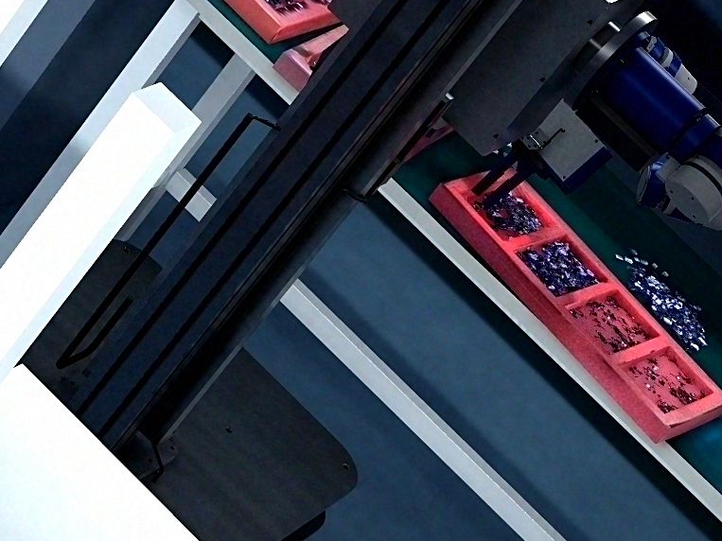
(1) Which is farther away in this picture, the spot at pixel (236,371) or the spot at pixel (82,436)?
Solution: the spot at pixel (236,371)
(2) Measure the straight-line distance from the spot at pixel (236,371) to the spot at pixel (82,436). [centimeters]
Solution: 187 cm
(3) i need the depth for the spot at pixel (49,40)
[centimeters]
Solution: 459 cm
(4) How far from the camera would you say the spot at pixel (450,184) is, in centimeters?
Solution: 429 cm
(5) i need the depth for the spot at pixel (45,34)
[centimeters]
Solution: 459 cm
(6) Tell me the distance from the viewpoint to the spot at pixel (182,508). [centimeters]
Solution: 397 cm
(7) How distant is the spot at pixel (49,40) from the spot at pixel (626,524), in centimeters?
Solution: 153 cm
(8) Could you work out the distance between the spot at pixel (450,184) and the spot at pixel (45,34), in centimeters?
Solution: 72 cm
